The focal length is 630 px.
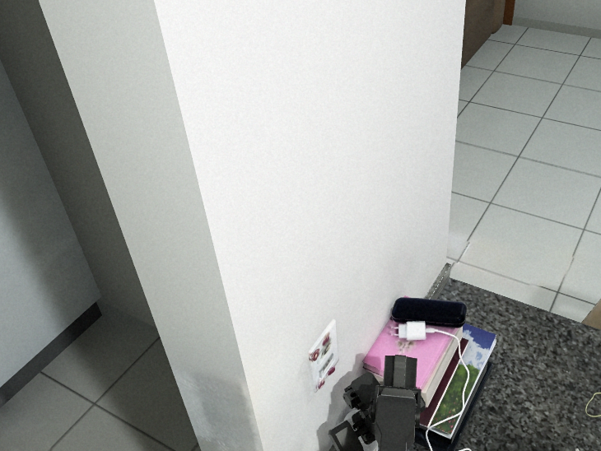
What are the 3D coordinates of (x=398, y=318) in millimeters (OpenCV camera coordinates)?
(216, 204, 1385)

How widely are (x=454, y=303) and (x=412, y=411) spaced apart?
445 mm

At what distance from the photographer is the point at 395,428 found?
0.97 meters

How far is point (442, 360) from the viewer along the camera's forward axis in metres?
1.34

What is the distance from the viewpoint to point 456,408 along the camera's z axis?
1.34m

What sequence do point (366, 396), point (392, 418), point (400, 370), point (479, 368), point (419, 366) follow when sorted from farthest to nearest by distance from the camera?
point (479, 368)
point (419, 366)
point (366, 396)
point (400, 370)
point (392, 418)

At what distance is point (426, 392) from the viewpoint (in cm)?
129.1

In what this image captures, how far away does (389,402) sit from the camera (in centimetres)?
99.9

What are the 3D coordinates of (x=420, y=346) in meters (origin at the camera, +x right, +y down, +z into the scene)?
(0.258, 0.259, 1.351)

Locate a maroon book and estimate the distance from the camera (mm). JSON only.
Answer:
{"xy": [423, 420], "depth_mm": 1308}

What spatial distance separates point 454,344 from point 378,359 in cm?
18.6

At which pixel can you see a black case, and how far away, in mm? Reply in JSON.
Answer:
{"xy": [439, 312], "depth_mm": 1363}

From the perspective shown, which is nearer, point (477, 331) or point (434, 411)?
point (434, 411)

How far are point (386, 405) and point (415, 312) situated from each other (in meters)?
0.41

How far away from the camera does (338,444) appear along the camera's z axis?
1127mm

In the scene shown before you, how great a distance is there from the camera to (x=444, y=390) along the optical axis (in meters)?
1.35

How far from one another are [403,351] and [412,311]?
0.09 meters

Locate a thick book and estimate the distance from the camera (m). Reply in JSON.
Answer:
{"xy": [440, 371], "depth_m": 1.340}

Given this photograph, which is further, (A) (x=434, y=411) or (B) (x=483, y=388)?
(B) (x=483, y=388)

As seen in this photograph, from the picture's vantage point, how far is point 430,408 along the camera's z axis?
52.13 inches

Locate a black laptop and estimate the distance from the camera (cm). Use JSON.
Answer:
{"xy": [441, 446], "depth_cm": 133.7}
